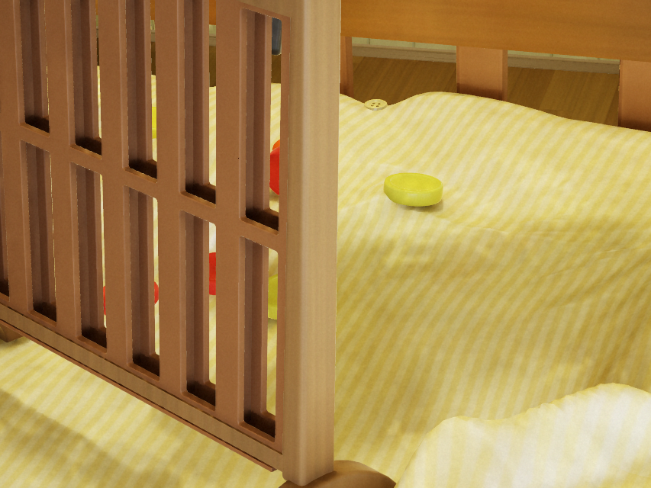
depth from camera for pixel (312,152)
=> 26.4in
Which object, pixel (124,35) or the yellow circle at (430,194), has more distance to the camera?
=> the yellow circle at (430,194)
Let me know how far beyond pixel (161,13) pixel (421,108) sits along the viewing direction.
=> 15.8in
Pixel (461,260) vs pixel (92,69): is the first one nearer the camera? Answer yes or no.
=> no
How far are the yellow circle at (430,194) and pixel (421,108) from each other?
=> 5.3in
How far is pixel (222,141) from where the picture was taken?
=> 27.6in
